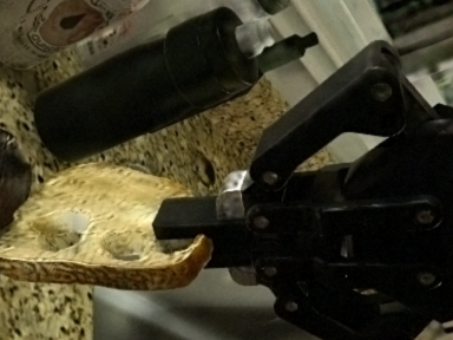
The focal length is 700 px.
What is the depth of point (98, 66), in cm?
60.3
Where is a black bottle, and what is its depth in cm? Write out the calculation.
Location: (110, 99)
Edge pixels: (112, 55), (145, 133)
Apparent size = √((145 − 112)² + (133 − 55)²) = 85 px
True size ≈ 7.0 cm
Distance = focal length × true size ÷ apparent size = 700 × 7.0 ÷ 85 = 57.6 cm
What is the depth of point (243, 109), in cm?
93.8
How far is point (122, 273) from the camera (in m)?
0.27
